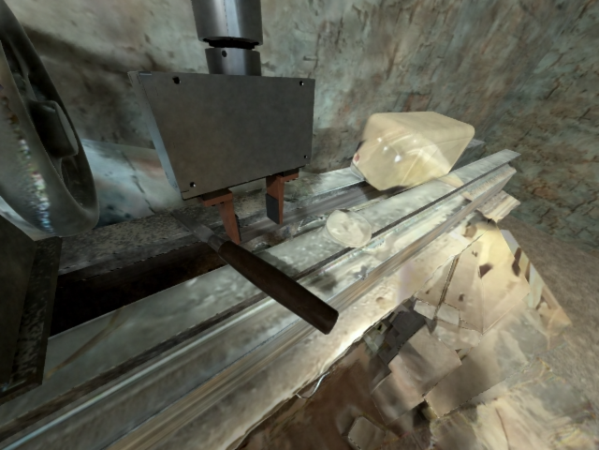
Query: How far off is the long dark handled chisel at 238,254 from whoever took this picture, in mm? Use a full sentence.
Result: From where the picture was taken, the long dark handled chisel at 238,254 is about 255 mm away.
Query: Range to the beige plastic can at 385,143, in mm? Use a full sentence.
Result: Looking through the camera, the beige plastic can at 385,143 is about 435 mm away.
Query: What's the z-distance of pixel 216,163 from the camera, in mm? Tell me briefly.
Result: Pixel 216,163 is at a depth of 167 mm.
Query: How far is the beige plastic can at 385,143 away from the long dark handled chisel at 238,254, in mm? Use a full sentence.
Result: The distance separating the beige plastic can at 385,143 and the long dark handled chisel at 238,254 is roughly 382 mm.
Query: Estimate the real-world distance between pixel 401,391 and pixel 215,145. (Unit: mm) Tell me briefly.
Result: From pixel 401,391 to pixel 215,145 it is 834 mm.
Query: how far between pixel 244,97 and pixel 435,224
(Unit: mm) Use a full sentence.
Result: The direct distance between pixel 244,97 and pixel 435,224 works out to 548 mm.
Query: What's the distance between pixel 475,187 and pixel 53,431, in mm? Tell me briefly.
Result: The 3D distance between pixel 475,187 and pixel 53,431 comes to 1046 mm.
